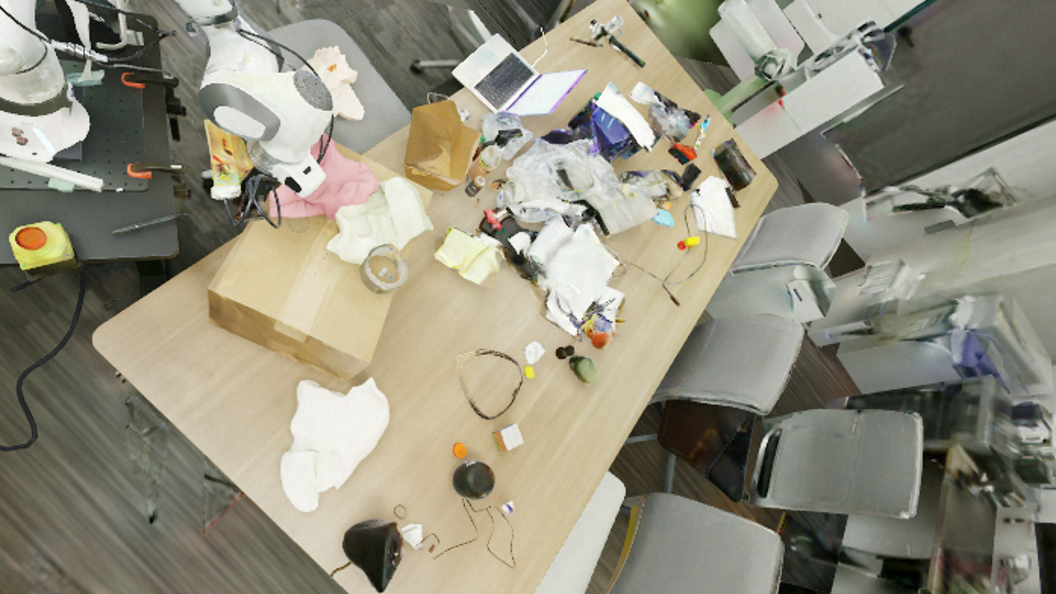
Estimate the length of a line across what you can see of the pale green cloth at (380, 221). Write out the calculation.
Physical size ≈ 24.9 cm
Edge pixels: (332, 251), (420, 197)
Size in the image = √((420 - 332)² + (251 - 197)²) = 103 px
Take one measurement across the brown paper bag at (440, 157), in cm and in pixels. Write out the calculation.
Physical size ≈ 27.2 cm
Edge pixels: (435, 189), (451, 100)
Size in the image = √((451 - 435)² + (189 - 100)²) = 90 px
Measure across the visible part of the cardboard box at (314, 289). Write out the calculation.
Physical size ≈ 34.0 cm
Edge pixels: (230, 253), (384, 320)
Size in the image = √((384 - 230)² + (320 - 253)²) = 168 px
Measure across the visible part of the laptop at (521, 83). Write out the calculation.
Physical size ≈ 38.4 cm
Edge pixels: (463, 60), (561, 100)
Size in the image = √((561 - 463)² + (100 - 60)²) = 106 px
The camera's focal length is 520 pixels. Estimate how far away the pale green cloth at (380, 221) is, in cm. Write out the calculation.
Distance from the camera = focal length · physical size / size in the image = 520 · 24.9 / 103 = 125.7 cm
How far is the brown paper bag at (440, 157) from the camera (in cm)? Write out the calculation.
Distance from the camera = focal length · physical size / size in the image = 520 · 27.2 / 90 = 157.2 cm
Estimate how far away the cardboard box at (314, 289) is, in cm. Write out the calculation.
Distance from the camera = focal length · physical size / size in the image = 520 · 34.0 / 168 = 105.2 cm
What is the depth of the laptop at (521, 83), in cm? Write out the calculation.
Distance from the camera = focal length · physical size / size in the image = 520 · 38.4 / 106 = 188.4 cm
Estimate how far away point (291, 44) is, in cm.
172.2
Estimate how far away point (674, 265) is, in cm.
201.2
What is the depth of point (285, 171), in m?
0.87
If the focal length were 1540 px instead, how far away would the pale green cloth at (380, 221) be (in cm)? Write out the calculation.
Distance from the camera = focal length · physical size / size in the image = 1540 · 24.9 / 103 = 372.3 cm
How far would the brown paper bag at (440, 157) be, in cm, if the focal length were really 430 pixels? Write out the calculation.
Distance from the camera = focal length · physical size / size in the image = 430 · 27.2 / 90 = 130.0 cm
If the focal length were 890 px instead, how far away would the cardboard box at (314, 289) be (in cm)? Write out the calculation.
Distance from the camera = focal length · physical size / size in the image = 890 · 34.0 / 168 = 180.1 cm
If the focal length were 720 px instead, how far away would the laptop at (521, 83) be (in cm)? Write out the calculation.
Distance from the camera = focal length · physical size / size in the image = 720 · 38.4 / 106 = 260.8 cm
